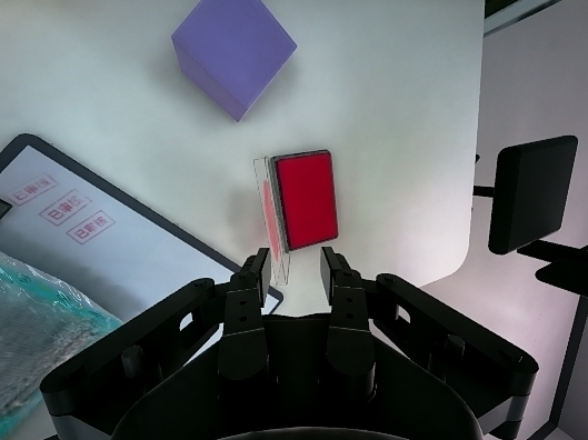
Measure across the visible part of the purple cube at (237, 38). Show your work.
Physical size ≈ 8.7 cm
Edges: (198, 86), (265, 6)
Size in pixels = sqrt((265 - 198)^2 + (86 - 6)^2) = 104 px
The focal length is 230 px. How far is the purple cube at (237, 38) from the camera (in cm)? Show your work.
Depth = focal length * physical size / size in pixels = 230 * 8.7 / 104 = 19.2 cm
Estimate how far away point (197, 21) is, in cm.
16.5
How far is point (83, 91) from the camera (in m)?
0.199
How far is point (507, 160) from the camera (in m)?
0.841
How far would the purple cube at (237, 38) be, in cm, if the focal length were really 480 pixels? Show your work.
Depth = focal length * physical size / size in pixels = 480 * 8.7 / 104 = 40.2 cm
